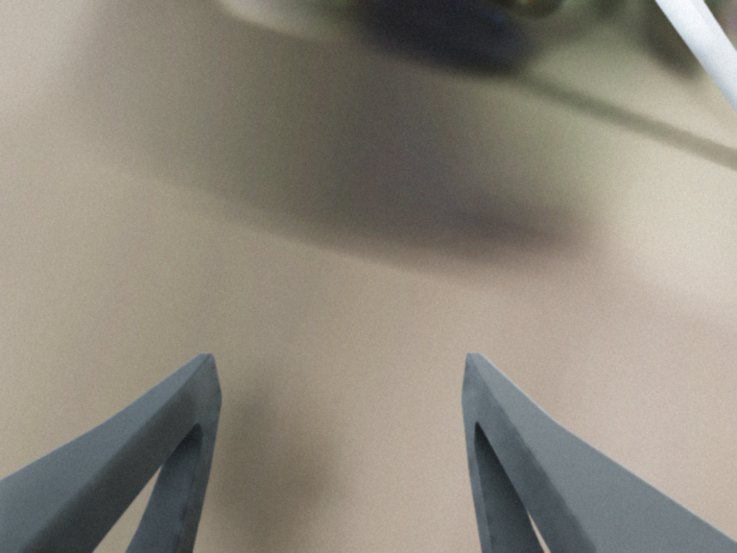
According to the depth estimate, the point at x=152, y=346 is 54.8 cm from the camera.
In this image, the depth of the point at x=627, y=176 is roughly 59.1 cm.
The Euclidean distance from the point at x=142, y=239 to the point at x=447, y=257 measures 32.2 cm.
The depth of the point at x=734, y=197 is 58.4 cm.
